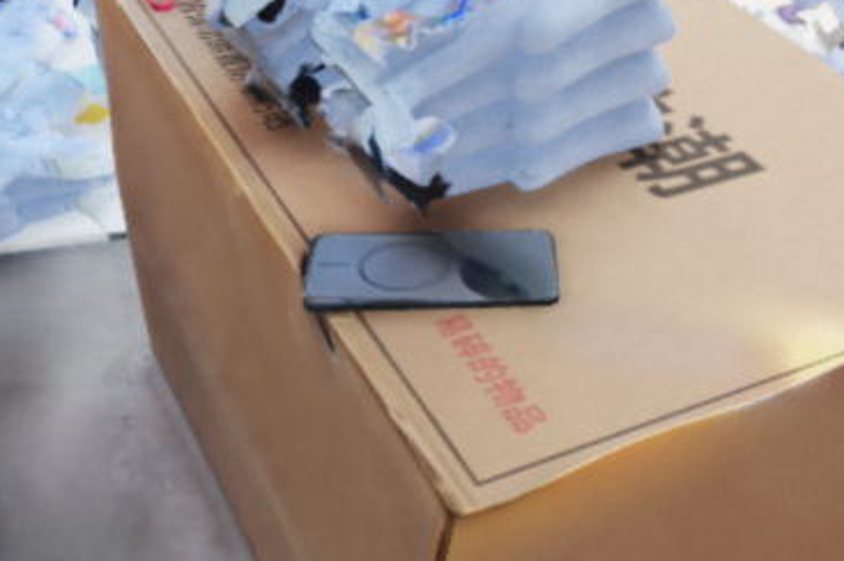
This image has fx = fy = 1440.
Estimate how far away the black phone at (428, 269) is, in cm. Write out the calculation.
Actual size ≈ 15.4 cm
Edge pixels: (305, 274), (558, 265)
Size in the image = √((558 − 305)² + (274 − 265)²) = 253 px
Depth = focal length × actual size / size in the image = 1440 × 15.4 / 253 = 87.7 cm
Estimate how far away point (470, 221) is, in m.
0.940
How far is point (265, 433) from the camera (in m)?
1.065
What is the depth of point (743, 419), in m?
0.797
